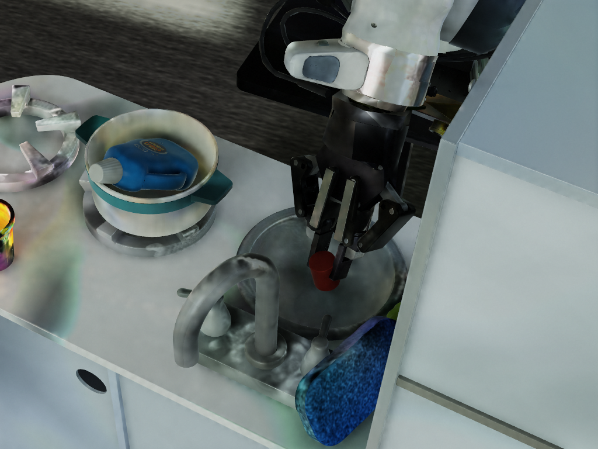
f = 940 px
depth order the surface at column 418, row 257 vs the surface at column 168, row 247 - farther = The surface at column 168, row 247.
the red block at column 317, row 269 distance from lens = 88.9 cm.
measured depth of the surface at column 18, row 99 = 100.7 cm.
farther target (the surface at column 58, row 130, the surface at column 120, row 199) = The surface at column 58, row 130.
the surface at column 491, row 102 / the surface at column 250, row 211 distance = 47.6 cm.
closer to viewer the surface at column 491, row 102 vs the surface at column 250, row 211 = The surface at column 491, row 102.
